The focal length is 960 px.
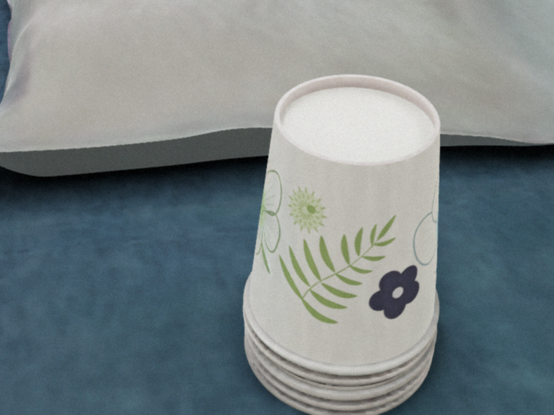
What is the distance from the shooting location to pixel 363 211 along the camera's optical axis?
0.954 ft

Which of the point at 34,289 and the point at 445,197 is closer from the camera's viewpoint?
the point at 34,289

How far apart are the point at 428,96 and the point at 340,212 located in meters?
0.18

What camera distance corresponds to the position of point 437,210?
1.035ft

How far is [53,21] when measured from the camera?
0.46 m

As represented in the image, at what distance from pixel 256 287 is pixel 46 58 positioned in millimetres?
174

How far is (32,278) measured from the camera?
39.1 cm

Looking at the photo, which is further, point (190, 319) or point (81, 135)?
point (81, 135)

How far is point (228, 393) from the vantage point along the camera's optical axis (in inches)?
13.59

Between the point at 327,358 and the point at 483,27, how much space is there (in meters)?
0.24

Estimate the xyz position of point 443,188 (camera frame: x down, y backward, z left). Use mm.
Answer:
(-9, -444, -78)

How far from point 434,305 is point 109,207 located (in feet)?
0.52

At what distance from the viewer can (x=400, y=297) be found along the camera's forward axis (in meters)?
0.31

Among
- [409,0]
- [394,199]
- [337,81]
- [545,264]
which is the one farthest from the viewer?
[409,0]

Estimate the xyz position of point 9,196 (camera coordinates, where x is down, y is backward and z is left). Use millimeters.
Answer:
(-5, -433, 121)

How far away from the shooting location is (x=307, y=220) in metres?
0.30

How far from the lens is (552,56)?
0.49 metres
